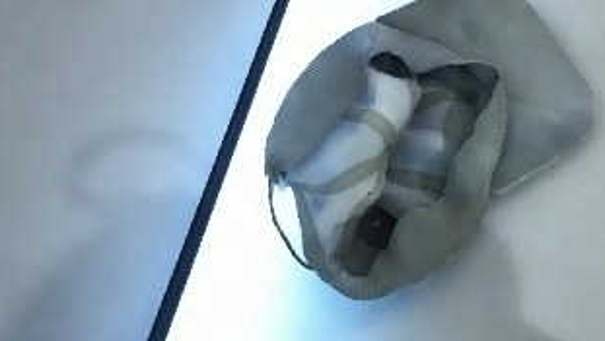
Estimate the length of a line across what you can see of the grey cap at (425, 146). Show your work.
Physical span ≈ 17.6 cm
Opposite edges: (332, 42), (486, 213)
Span in the image = √((486 - 332)² + (213 - 42)²) = 230 px
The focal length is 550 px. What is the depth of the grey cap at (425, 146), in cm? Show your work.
Distance from the camera = focal length · physical span / span in the image = 550 · 17.6 / 230 = 42.1 cm
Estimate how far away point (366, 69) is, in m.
0.422
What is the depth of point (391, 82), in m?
0.412
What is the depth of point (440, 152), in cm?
41.5
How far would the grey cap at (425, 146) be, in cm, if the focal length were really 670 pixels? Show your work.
Distance from the camera = focal length · physical span / span in the image = 670 · 17.6 / 230 = 51.3 cm
